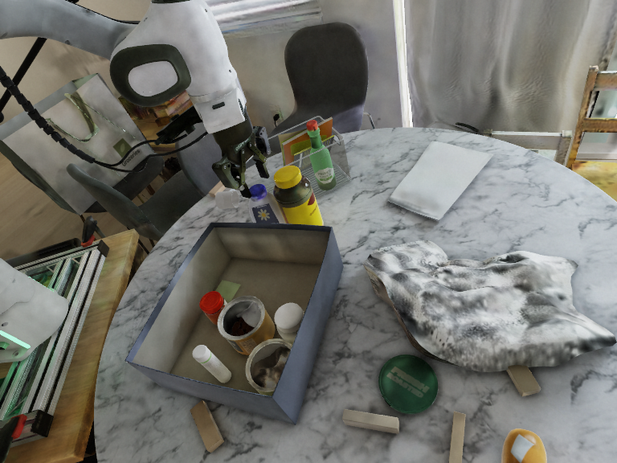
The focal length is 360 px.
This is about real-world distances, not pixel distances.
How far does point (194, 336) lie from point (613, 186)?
1.531 meters

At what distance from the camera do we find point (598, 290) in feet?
1.872

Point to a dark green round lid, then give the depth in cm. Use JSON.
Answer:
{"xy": [399, 378], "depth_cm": 54.9}

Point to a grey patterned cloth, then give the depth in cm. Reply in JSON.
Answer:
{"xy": [496, 306], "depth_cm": 55.6}

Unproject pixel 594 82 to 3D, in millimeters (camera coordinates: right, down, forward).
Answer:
(976, -510, 1234)

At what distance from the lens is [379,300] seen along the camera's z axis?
658mm

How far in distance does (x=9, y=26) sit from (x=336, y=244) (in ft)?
1.894

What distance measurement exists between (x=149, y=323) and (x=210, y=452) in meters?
0.226

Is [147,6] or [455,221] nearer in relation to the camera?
[455,221]

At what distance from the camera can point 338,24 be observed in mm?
1643

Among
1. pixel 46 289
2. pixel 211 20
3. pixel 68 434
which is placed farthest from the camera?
pixel 46 289

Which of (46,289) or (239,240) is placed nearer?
(239,240)

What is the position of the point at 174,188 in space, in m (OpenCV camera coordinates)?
(-0.618, -0.199, 1.668)

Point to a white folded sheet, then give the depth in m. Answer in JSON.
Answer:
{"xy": [458, 170], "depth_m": 0.825}

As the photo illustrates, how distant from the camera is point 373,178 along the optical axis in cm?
90.0

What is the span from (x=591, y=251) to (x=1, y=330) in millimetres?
1118

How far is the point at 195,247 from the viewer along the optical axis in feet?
2.353

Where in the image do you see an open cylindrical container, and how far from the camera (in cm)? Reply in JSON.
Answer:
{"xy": [251, 325], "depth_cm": 65.1}

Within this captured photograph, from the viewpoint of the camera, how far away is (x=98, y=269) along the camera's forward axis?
3.147ft

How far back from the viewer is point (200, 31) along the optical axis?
1.699ft

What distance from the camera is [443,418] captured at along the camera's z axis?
50.3cm
